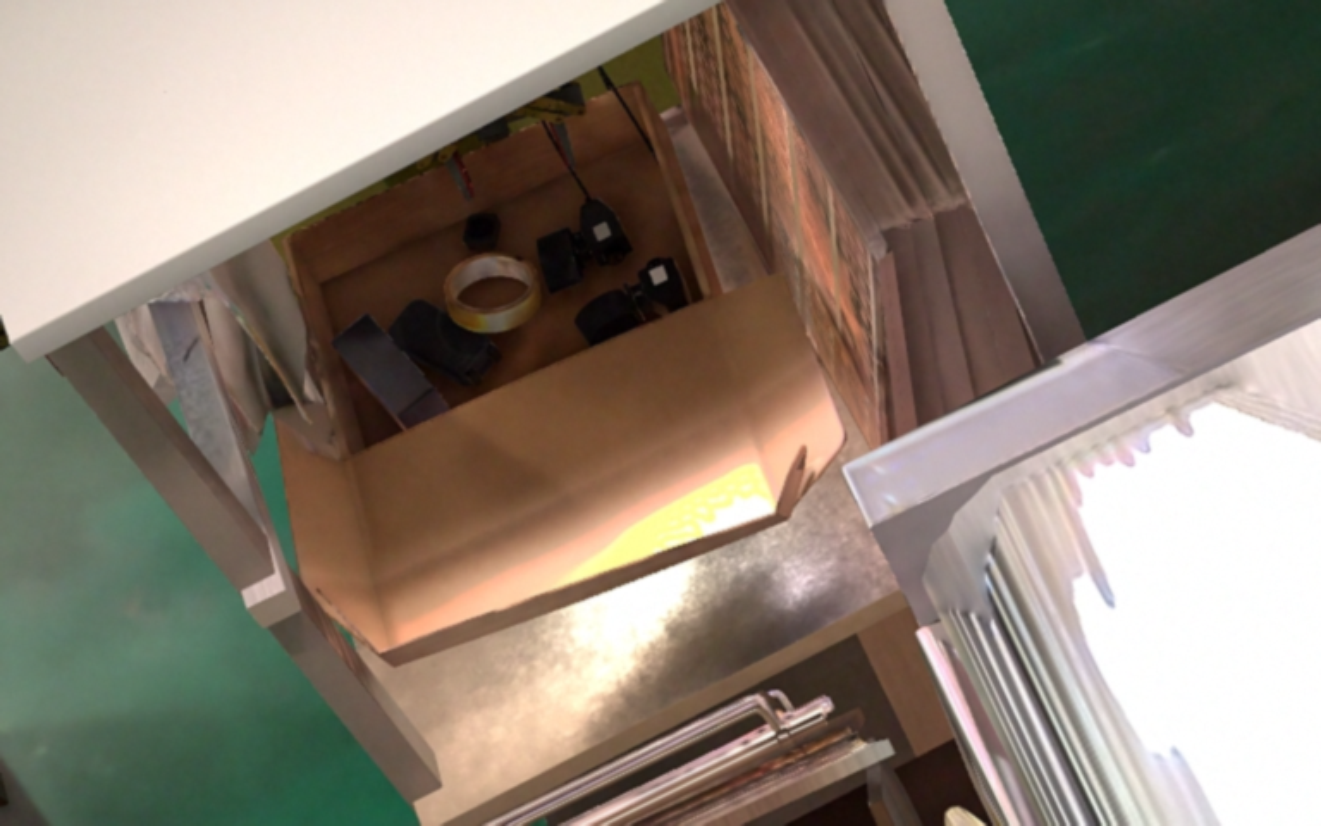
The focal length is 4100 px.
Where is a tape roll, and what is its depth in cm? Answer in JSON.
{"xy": [499, 322], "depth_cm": 373.7}
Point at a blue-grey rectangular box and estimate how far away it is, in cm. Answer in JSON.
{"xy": [391, 369], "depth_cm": 373.2}
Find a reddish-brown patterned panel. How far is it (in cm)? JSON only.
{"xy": [829, 276], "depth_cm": 350.1}
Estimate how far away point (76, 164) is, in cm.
294.6
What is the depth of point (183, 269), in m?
2.882
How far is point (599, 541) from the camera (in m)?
3.511
